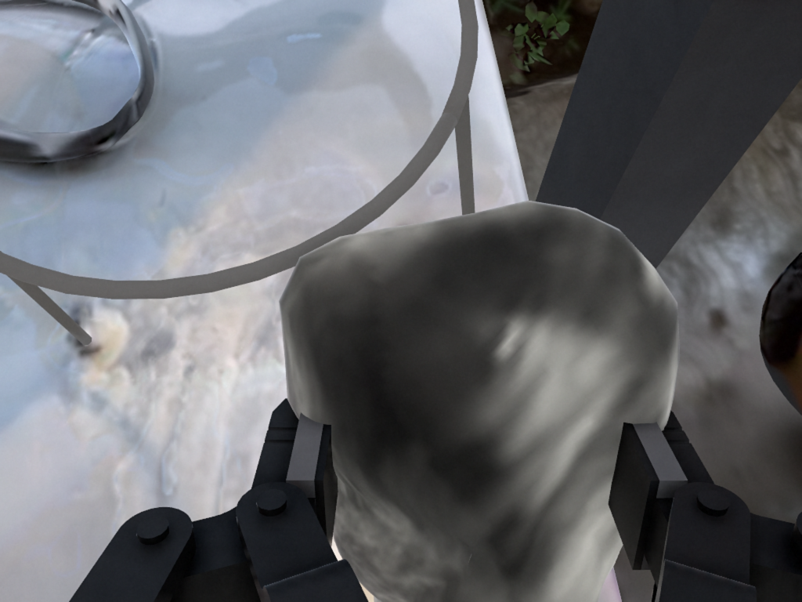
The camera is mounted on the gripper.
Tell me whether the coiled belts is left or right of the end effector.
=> Left
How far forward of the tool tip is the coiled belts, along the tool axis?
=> 19.1 cm
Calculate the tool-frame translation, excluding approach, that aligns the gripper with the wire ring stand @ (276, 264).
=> 4.5 cm left; 2.8 cm up
